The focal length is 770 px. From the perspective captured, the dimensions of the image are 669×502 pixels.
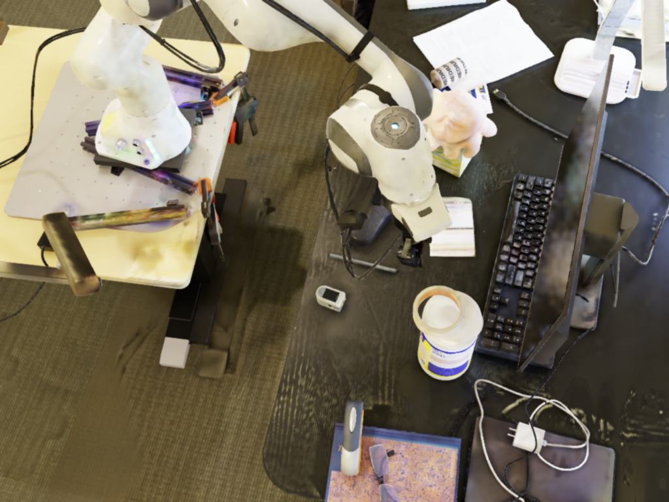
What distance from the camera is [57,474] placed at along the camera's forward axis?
2241mm

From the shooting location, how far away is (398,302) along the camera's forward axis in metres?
1.652

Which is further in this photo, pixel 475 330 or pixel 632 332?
pixel 632 332

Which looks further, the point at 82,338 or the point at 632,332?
the point at 82,338

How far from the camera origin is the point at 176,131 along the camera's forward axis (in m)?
1.730

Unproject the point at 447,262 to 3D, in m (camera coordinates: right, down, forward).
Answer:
(0.249, 0.025, 1.691)

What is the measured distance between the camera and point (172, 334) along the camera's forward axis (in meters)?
2.357

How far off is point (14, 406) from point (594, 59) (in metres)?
1.923

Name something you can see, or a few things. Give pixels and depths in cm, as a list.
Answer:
- tape roll (426, 294): 140.8 cm
- white paper sheet (515, 48): 196.2 cm
- black computer monitor (567, 247): 131.0 cm

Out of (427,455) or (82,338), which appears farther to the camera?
(82,338)

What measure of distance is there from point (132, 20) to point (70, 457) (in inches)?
55.63

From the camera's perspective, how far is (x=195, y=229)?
1.728 m

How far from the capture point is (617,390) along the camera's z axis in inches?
60.63

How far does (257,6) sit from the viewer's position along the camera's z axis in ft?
3.655

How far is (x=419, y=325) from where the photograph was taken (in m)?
1.384

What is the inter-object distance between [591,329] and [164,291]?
1.441m

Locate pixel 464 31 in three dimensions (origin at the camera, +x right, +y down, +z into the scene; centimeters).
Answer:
(33.7, -56.7, 199.5)

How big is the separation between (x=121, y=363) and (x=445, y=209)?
60.55 inches
